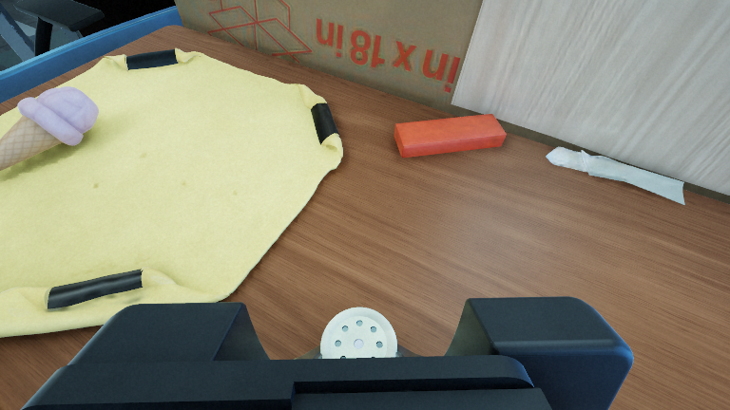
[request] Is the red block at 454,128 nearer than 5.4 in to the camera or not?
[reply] no
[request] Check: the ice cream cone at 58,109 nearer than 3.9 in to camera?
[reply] no
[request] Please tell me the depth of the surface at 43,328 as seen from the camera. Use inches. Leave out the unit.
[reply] 6.7
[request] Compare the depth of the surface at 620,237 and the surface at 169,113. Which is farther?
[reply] surface at 169,113
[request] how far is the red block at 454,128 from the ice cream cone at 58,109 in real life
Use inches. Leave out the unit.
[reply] 12.0
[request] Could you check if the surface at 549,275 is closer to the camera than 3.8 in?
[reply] no
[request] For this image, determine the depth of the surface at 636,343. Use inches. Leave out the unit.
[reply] 7.0
